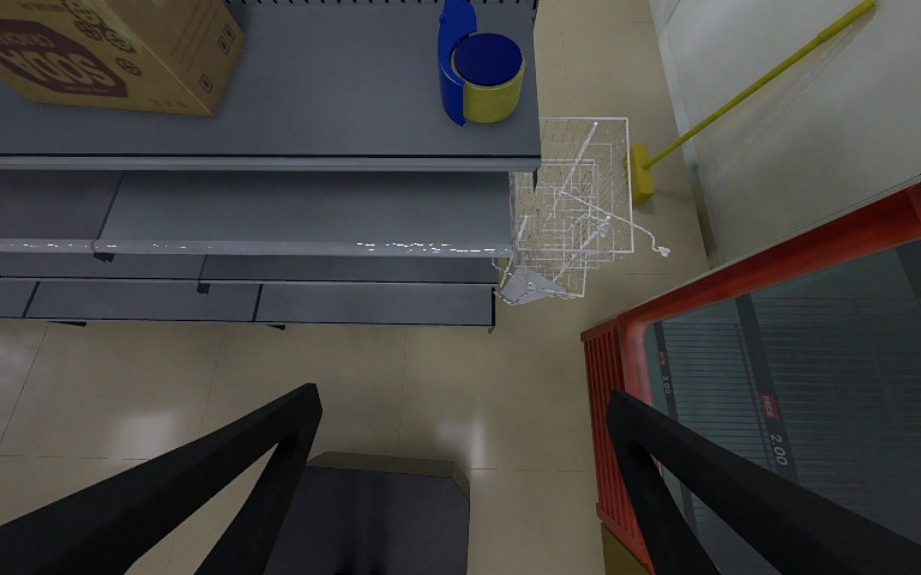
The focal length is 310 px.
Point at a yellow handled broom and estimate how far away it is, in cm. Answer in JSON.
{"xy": [638, 177], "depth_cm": 142.3}
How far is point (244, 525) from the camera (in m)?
0.081
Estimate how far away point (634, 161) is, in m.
1.453
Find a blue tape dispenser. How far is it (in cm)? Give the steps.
Location: (489, 66)
Endpoints: (437, 64), (523, 58)
Size in the image = √((523 - 437)² + (64 - 58)²) = 86 px
Real size ≈ 10.0 cm
Depth = focal length × real size / size in the image = 310 × 10.0 / 86 = 36.0 cm
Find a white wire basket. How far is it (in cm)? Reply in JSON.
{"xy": [600, 228], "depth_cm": 73.0}
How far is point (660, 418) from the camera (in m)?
0.081
